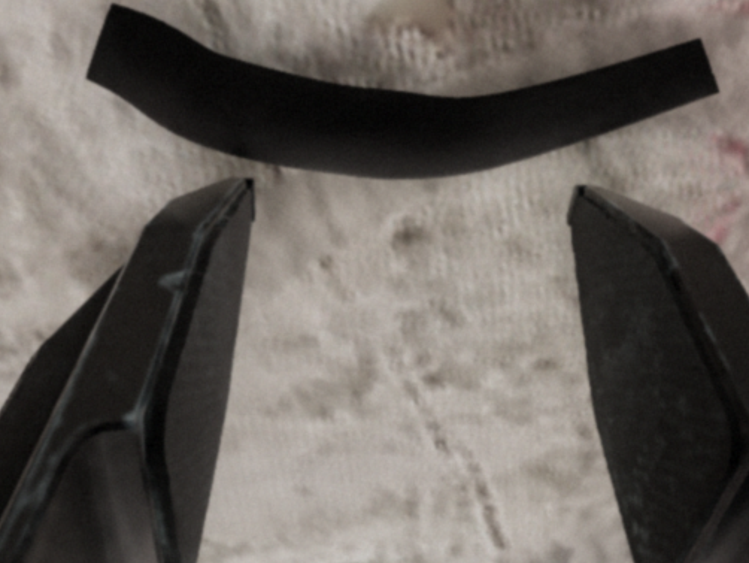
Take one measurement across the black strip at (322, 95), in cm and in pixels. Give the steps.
Real size ≈ 7.2 cm
Edge pixels: (94, 82), (656, 115)
Apparent size = sqrt((656 - 94)^2 + (115 - 82)^2) = 563 px
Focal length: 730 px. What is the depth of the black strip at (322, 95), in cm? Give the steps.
Depth = focal length * real size / apparent size = 730 * 7.2 / 563 = 9.3 cm
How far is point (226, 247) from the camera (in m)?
0.081
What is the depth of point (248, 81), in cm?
9.4
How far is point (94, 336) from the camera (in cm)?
6.0
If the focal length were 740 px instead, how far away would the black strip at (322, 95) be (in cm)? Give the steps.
Depth = focal length * real size / apparent size = 740 * 7.2 / 563 = 9.5 cm
